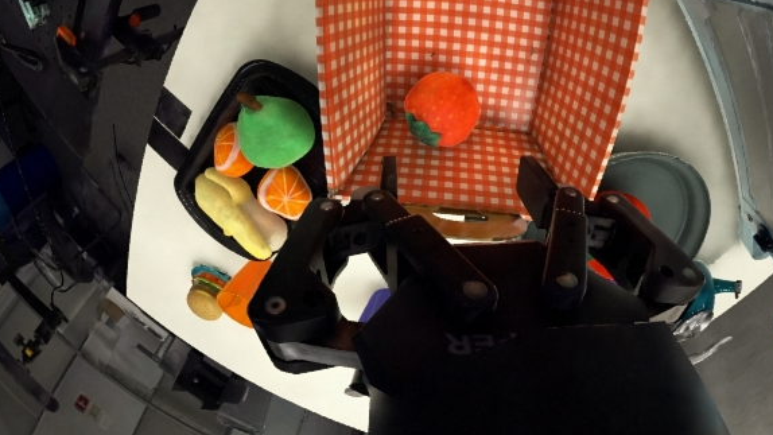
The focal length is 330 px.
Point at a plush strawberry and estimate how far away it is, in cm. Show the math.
Position in the image: (434, 108)
Endpoints: (438, 71), (445, 146)
Apparent span = √((445 - 438)² + (146 - 71)²) = 75 px
Real span ≈ 5.5 cm
Distance = focal length · real span / apparent span = 330 · 5.5 / 75 = 24.2 cm
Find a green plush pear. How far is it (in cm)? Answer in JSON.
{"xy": [267, 128], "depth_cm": 22.6}
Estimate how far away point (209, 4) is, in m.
0.252
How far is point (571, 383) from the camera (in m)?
0.035
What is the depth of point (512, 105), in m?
0.263
